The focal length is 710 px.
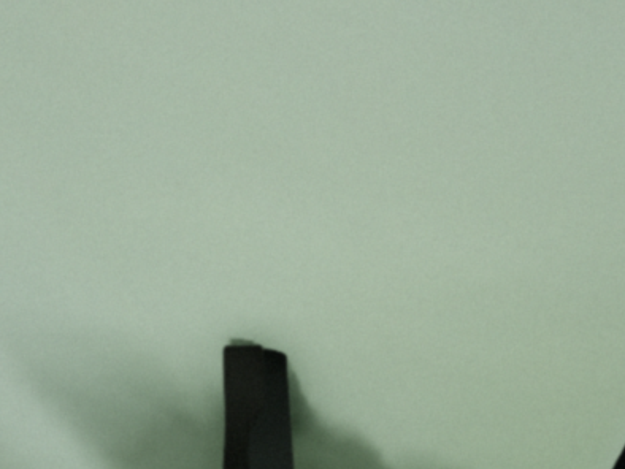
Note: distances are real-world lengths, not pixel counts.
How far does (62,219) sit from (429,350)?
0.218 ft

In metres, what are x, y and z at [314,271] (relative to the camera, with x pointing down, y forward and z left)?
(0.005, 0.103, 0.000)

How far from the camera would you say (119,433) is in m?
0.16

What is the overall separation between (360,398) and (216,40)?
60 mm

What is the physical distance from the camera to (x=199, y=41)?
0.281ft

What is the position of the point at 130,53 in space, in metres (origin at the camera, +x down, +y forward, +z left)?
(-0.023, 0.092, 0.023)

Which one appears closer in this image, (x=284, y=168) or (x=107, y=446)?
(x=284, y=168)

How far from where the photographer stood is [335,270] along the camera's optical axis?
0.10 m

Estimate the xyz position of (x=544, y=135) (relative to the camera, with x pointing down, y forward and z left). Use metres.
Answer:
(-0.010, 0.074, -0.023)

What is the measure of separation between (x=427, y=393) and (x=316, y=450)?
0.101 feet

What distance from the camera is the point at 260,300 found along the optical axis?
0.366 ft

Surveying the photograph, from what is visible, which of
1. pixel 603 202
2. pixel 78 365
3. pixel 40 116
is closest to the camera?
pixel 603 202

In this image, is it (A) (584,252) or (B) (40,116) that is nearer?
(A) (584,252)

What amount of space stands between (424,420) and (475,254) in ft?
0.11

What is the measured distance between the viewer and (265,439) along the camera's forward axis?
0.339 feet

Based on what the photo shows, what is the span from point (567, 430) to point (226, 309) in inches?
2.14

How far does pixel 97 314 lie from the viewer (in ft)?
0.44

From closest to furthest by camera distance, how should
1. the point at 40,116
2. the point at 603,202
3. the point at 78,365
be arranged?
the point at 603,202 → the point at 40,116 → the point at 78,365

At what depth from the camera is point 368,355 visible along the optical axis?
10.8 centimetres

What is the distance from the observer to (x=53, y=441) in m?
0.18

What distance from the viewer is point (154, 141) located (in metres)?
0.10

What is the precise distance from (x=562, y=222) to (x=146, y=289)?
72 millimetres

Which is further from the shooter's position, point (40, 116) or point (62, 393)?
point (62, 393)
